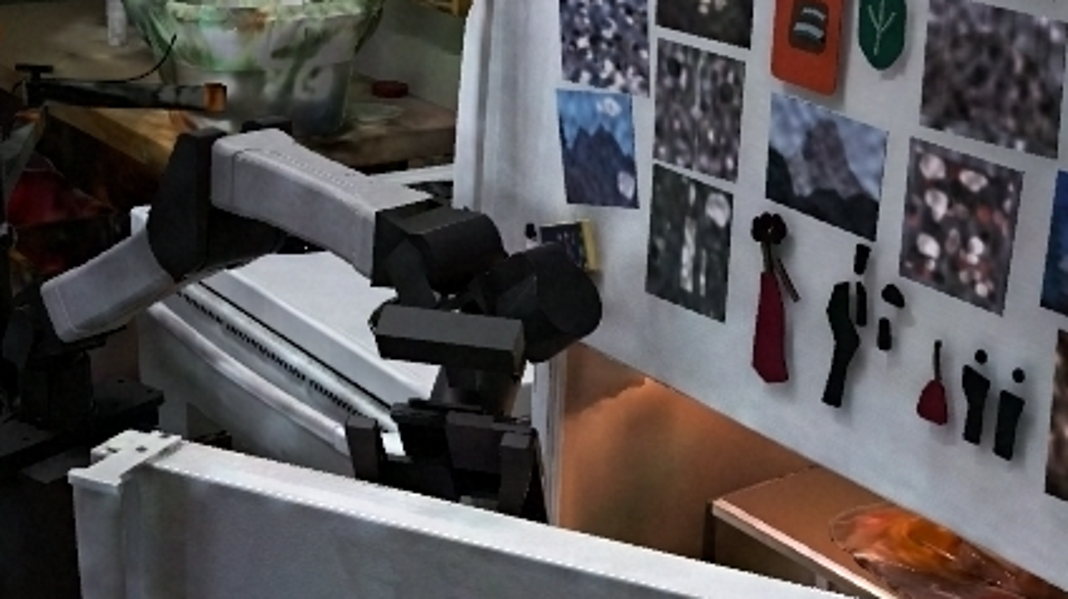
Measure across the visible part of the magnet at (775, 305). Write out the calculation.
Real size ≈ 11.3 cm
Endpoints: (775, 213), (775, 382)
Size in the image = 382 - 213 = 169 px
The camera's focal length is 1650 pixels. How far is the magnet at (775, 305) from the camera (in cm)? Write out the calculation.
Depth = focal length * real size / size in the image = 1650 * 11.3 / 169 = 110.3 cm
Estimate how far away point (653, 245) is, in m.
1.161
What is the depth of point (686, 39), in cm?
109.8
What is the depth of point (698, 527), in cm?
154.1
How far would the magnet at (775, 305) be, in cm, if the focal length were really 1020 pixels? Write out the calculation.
Depth = focal length * real size / size in the image = 1020 * 11.3 / 169 = 68.2 cm
